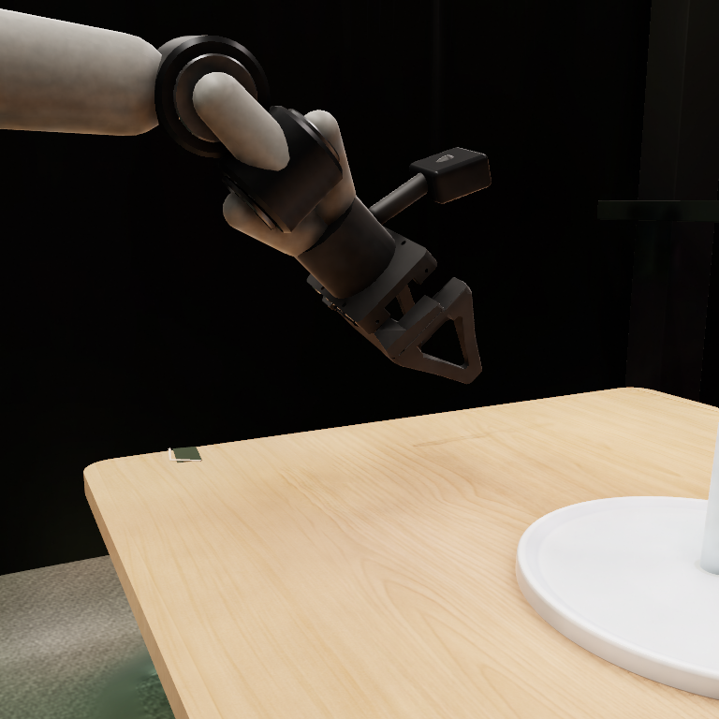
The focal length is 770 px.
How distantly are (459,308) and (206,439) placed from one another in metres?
1.061

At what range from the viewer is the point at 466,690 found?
328mm

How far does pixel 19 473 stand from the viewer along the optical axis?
1344mm

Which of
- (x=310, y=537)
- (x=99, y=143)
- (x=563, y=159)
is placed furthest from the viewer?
(x=563, y=159)

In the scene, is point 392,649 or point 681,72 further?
point 681,72

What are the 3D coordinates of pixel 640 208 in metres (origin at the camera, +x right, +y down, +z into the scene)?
(0.572, -0.307, 1.573)

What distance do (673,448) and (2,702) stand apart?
115.8 centimetres

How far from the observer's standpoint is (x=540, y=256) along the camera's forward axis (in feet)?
5.710

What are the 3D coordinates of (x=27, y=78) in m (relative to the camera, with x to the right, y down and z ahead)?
(-0.165, -0.140, 0.385)

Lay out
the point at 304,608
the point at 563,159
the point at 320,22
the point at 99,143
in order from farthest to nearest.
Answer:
the point at 563,159 > the point at 320,22 > the point at 99,143 > the point at 304,608

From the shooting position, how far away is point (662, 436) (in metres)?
0.684

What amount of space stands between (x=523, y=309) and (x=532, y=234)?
16.7 centimetres

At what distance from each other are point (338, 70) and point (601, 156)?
660 millimetres

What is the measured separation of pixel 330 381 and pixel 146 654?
60.9cm

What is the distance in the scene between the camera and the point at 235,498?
0.541 m

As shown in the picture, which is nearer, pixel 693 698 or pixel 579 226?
pixel 693 698

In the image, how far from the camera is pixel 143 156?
52.33 inches

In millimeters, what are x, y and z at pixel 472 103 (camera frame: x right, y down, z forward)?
(236, -536, 1619)

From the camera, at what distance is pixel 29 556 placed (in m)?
1.380

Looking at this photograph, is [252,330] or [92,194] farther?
[252,330]

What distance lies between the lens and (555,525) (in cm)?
47.5

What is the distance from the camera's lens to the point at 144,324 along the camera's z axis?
4.533 ft

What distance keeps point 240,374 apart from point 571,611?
1163mm
